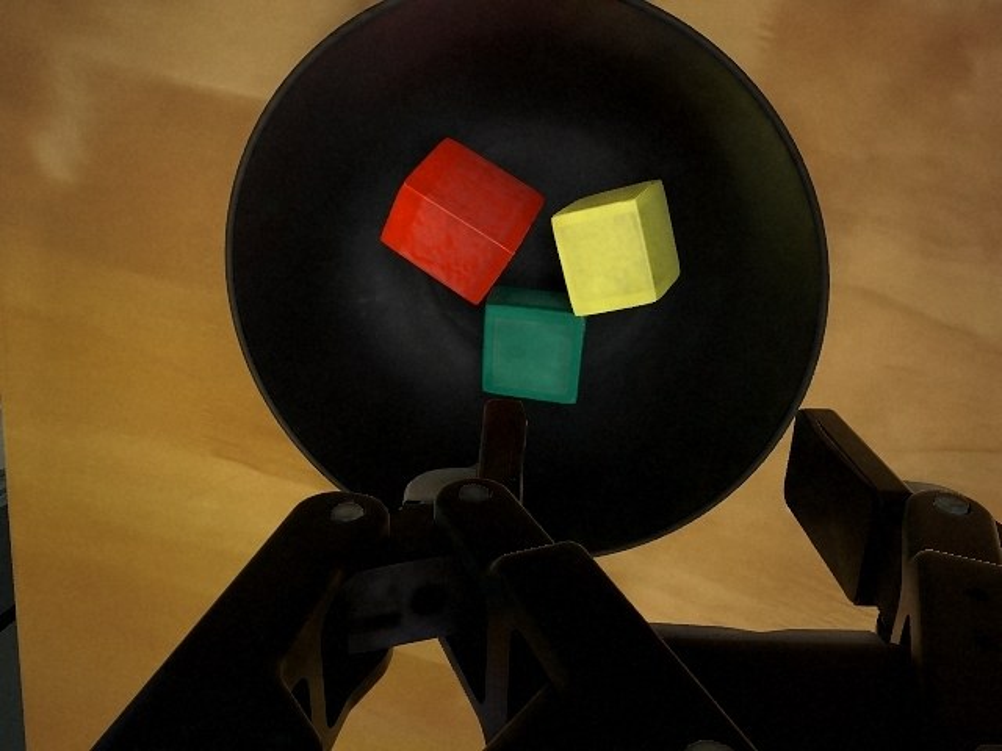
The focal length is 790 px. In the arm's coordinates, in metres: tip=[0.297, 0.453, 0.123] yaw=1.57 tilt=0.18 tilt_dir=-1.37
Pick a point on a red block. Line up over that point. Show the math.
Red block: pixel (476, 230)
Where the gripper would land: (656, 283)
Offset right in the image ≈ -0.056 m
Offset up in the image ≈ 0.023 m
Image right, in the arm's axes = (cos(yaw), sin(yaw)) = (cos(1.57), sin(1.57)) = (0.001, 1.000)
Image up, in the arm's axes = (-sin(yaw), cos(yaw)) = (-1.000, 0.001)
Move = offset right × image right + offset up × image up = -0.056 × (0.001, 1.000) + 0.023 × (-1.000, 0.001) = (-0.023, -0.056) m
Goal = tip + move = (0.297, 0.453) + (-0.023, -0.056) = (0.274, 0.397) m
Distance to move = √((-0.023)² + (-0.056)²) = 0.061 m
Already lined up (within 0.02 m)? 0.061 ≥ 0.02, so no
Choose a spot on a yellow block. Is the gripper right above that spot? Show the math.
Yellow block: pixel (598, 265)
Where the gripper would land: (656, 283)
Offset right in the image ≈ -0.019 m
Offset up in the image ≈ 0.012 m
Image right, in the arm's axes = (cos(yaw), sin(yaw)) = (cos(1.57), sin(1.57)) = (0.001, 1.000)
Image up, in the arm's axes = (-sin(yaw), cos(yaw)) = (-1.000, 0.001)
Move = offset right × image right + offset up × image up = -0.019 × (0.001, 1.000) + 0.012 × (-1.000, 0.001) = (-0.012, -0.019) m
Goal = tip + move = (0.297, 0.453) + (-0.012, -0.019) = (0.285, 0.434) m
Distance to move = √((-0.012)² + (-0.019)²) = 0.022 m
Lined up (within 0.02 m)? 0.022 ≥ 0.02, so no
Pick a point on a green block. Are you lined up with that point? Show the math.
Green block: pixel (523, 355)
Where the gripper would land: (656, 283)
Offset right in the image ≈ -0.042 m
Offset up in the image ≈ -0.023 m
Image right, in the arm's axes = (cos(yaw), sin(yaw)) = (cos(1.57), sin(1.57)) = (0.001, 1.000)
Image up, in the arm's axes = (-sin(yaw), cos(yaw)) = (-1.000, 0.001)
Move = offset right × image right + offset up × image up = -0.042 × (0.001, 1.000) + (-0.023) × (-1.000, 0.001) = (0.023, -0.042) m
Goal = tip + move = (0.297, 0.453) + (0.023, -0.042) = (0.320, 0.411) m
Distance to move = √(0.023² + (-0.042)²) = 0.048 m
Lined up (within 0.02 m)? 0.048 ≥ 0.02, so no
